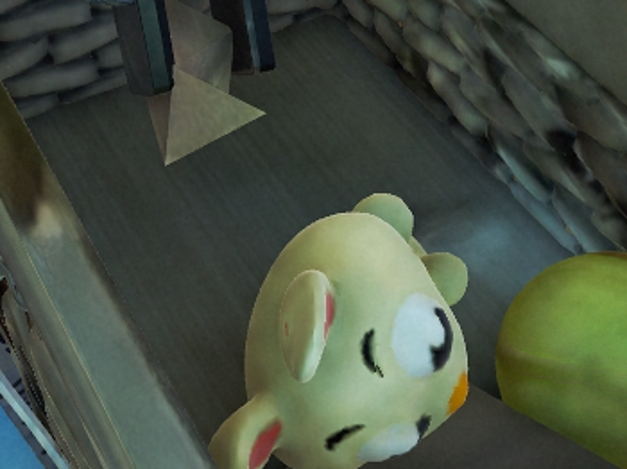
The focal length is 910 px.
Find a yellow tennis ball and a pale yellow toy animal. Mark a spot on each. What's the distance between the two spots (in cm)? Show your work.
Yellow tennis ball: at (617, 358), depth ≈ 22.4 cm
Pale yellow toy animal: at (350, 332), depth ≈ 19.2 cm
Offset in the image plane ≈ 6.9 cm
Depth offset = 22.4 - 19.2 = 3.2 cm
Distance = √(offset in the image plane² + depth offset²) = √(6.9² + 3.2²) = 7.6 cm
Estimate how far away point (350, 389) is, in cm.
19.0
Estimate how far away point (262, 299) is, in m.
0.213
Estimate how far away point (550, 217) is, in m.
0.318
